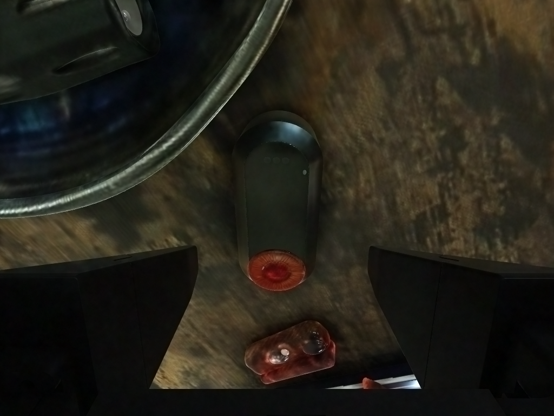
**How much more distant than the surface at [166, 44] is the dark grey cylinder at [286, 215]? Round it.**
My estimate is 4 cm.

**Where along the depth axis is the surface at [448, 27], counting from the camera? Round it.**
Looks like 16 cm.

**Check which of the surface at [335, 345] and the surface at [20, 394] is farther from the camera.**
Farther: the surface at [335, 345]

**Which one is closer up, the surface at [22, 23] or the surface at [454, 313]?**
The surface at [454, 313] is nearer.

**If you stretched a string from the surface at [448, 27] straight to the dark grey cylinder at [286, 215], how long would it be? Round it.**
I get 10 cm.

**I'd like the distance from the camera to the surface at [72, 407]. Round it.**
It's about 7 cm away.

